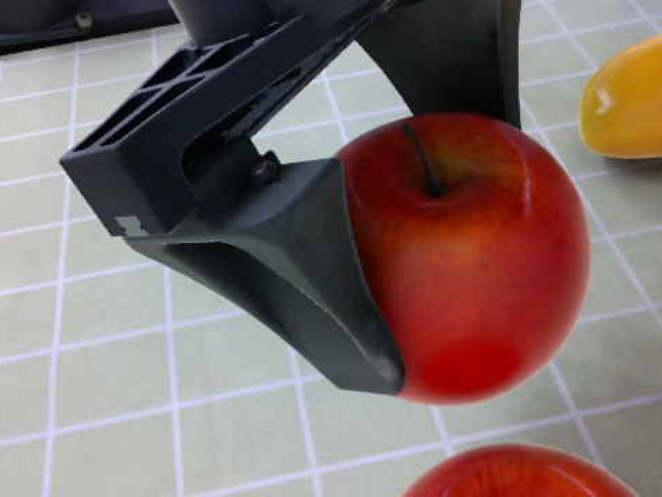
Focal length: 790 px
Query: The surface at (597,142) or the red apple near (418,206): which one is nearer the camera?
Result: Between the surface at (597,142) and the red apple near (418,206), the one closer to the camera is the red apple near (418,206).
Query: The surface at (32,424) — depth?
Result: In this image, the depth of the surface at (32,424) is roughly 29.8 cm.
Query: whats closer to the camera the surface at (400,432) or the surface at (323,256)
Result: When the surface at (400,432) and the surface at (323,256) are compared by distance to the camera, the closer is the surface at (323,256).
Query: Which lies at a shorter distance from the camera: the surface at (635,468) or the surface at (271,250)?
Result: Comparing how far the surface at (635,468) and the surface at (271,250) are from the camera, the nearer is the surface at (271,250).
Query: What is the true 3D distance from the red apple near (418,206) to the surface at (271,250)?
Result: As the crow flies, the red apple near (418,206) to the surface at (271,250) is 4.9 cm.
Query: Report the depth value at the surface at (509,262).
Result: The depth of the surface at (509,262) is 18.0 cm.
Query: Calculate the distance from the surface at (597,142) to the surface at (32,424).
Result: The Euclidean distance from the surface at (597,142) to the surface at (32,424) measures 26.2 cm.
